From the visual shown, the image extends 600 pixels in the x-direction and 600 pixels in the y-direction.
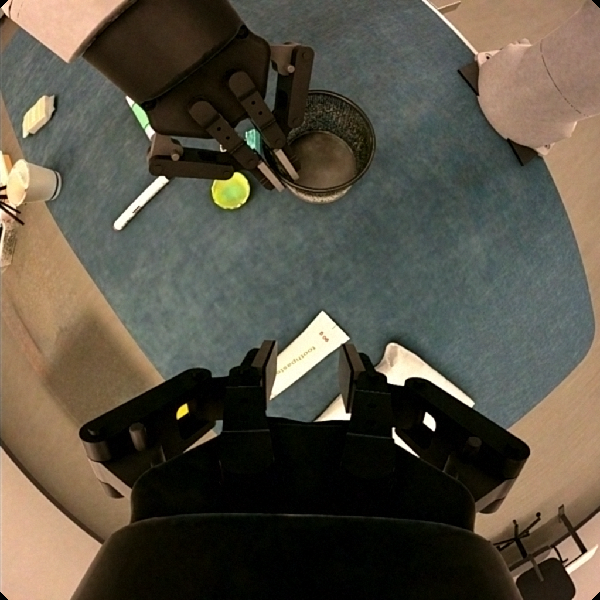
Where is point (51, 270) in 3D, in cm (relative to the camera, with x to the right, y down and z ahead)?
(-138.2, -16.5, 118.3)

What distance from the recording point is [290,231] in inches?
14.13

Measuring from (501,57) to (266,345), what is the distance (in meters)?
0.450

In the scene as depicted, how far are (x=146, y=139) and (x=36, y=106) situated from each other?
0.987 ft

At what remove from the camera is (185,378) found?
0.101 meters

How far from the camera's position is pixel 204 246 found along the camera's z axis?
0.369 m

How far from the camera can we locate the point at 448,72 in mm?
282

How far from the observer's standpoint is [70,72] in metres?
0.290

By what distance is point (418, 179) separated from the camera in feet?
1.085

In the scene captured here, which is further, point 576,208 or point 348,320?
point 576,208

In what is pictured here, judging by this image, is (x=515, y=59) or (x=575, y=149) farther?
(x=575, y=149)

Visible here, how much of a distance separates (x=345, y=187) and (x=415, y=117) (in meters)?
0.221

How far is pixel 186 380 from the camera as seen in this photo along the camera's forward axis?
10.0 cm

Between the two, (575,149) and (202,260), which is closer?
(202,260)

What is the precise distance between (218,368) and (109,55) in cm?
40.6

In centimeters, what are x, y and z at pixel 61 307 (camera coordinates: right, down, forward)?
(-134.2, 4.1, 123.7)

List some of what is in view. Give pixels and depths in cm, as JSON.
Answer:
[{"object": "yellow-green disc", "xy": [237, 184], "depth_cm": 34.3}, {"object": "white paper cup", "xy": [44, 188], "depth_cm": 31.2}, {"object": "white tube", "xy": [290, 369], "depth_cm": 38.1}, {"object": "black pen cup", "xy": [319, 154], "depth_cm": 28.5}]

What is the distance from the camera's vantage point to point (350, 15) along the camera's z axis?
0.873 feet
